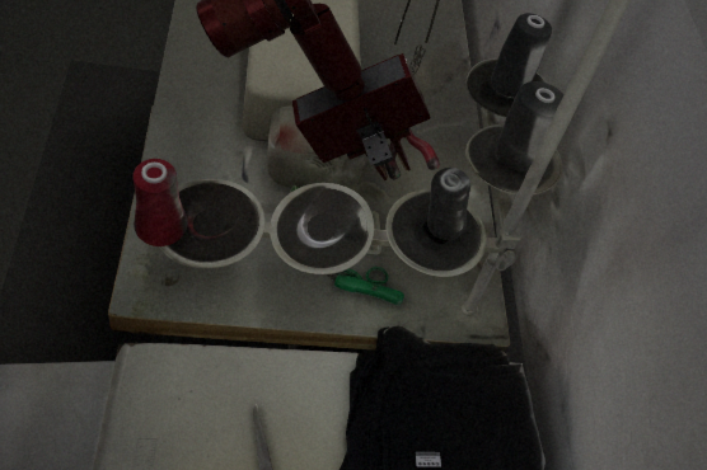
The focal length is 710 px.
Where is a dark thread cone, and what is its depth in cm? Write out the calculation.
Pixel: (518, 48)
Opposite edges: (505, 95), (537, 15)
Apparent size = sqrt((537 - 505)**2 + (95 - 15)**2) = 86 px
Real size ~ 11.4 cm
Distance = focal length * real size / apparent size = 710 * 11.4 / 86 = 94.1 cm
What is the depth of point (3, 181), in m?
1.803
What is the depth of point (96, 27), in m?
2.187
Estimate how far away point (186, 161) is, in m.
1.033
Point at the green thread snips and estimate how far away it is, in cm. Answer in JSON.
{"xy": [380, 291], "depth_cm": 97.1}
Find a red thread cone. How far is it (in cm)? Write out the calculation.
Pixel: (167, 221)
Opposite edges: (136, 202), (180, 202)
Apparent size = 180 - 136 = 44 px
Real size ~ 4.3 cm
Distance = focal length * real size / apparent size = 710 * 4.3 / 44 = 69.4 cm
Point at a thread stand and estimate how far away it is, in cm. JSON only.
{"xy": [303, 222], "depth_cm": 83.2}
